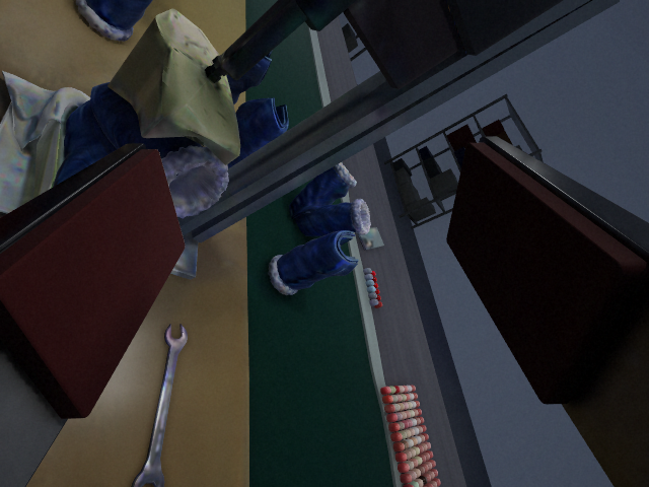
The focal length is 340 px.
What is the lateral distance, with direction, from the gripper tips to the white crumpled sheet @ 37,108? A rough figure will do. Write numbers in words.
Eleven inches left.
how much distance between gripper fingers and the pale angular block @ 163,71
A rough figure will do. Write numbers in words.
Nine inches.
Tell me the gap between the fingertips and the steel wrench @ 156,479. A rough figure will do. Write numbers in words.
Fourteen inches.
Work out how far left or right the spot at 187,187 is from the claw. A rough figure will do. Write numbers in words.
Five inches left.
L/R offset to the spot at 494,12 from the tips? A rough figure will do. Write numbers in words.
Five inches right.
Still short of the white crumpled sheet @ 37,108 after the jaws advance 4.6 inches straight ahead?
Yes.
would 8 inches of forward travel leave the gripper short of the spot at 84,449
No.
